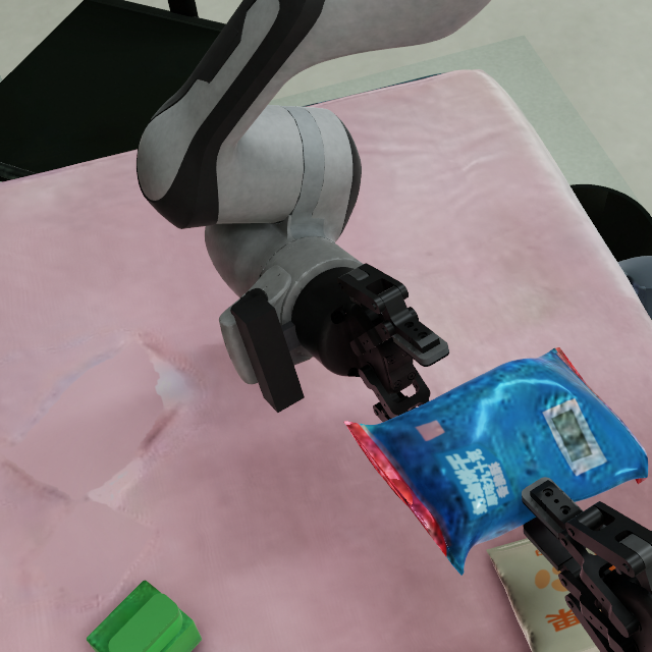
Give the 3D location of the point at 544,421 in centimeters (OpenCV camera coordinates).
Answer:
(14.0, 6.1, 66.6)

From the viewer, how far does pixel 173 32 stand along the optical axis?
5.996ft

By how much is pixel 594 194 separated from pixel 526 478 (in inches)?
46.02

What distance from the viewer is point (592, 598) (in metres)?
0.619

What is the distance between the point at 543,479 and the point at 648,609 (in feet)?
0.367

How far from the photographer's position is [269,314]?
2.519 ft

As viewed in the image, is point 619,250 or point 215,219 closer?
point 215,219

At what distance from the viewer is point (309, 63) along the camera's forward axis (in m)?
0.704

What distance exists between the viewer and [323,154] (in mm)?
829

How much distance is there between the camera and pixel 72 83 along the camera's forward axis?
1.764 m

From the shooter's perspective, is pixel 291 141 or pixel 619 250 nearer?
pixel 291 141

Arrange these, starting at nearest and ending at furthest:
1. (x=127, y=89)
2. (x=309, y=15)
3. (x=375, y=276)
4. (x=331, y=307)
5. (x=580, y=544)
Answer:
(x=580, y=544), (x=309, y=15), (x=375, y=276), (x=331, y=307), (x=127, y=89)

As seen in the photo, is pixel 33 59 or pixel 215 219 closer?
pixel 215 219

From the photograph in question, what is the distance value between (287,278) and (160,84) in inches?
40.83

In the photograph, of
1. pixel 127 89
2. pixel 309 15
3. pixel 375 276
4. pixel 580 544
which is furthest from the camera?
pixel 127 89

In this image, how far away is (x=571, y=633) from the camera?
2.627 ft

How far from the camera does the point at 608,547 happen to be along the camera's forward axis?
0.559m

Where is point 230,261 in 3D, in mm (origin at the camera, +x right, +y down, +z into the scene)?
(-81, -55, 879)

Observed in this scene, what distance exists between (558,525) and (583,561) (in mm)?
29

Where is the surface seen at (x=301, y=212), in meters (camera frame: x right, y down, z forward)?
(-0.020, -0.092, 0.845)

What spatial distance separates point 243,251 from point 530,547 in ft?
1.130

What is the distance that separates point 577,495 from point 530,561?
22.1 cm

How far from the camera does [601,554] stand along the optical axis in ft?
1.872
